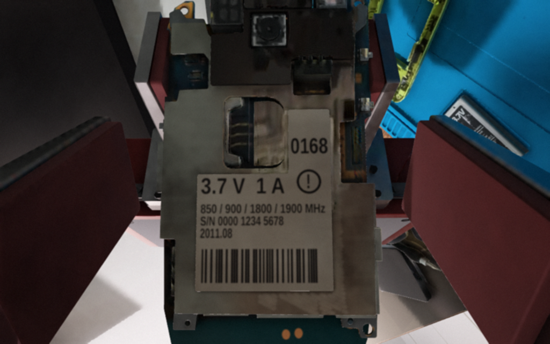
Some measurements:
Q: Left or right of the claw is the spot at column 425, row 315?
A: Should be right.
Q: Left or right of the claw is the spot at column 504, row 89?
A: Should be right.
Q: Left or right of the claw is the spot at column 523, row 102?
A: Should be right.
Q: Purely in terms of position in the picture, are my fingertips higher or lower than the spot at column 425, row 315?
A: In the picture, the fingertips appear higher than the spot at column 425, row 315.
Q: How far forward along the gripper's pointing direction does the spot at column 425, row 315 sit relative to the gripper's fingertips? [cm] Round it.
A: 22 cm in the pointing direction.
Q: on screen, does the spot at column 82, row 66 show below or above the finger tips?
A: In the image, the spot at column 82, row 66 is above the finger tips.
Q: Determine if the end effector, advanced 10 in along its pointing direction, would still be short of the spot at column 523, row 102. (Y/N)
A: N
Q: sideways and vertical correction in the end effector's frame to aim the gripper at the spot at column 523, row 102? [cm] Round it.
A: Move 16 cm right and 2 cm down.
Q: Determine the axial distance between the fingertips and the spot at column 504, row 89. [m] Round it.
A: About 0.14 m.
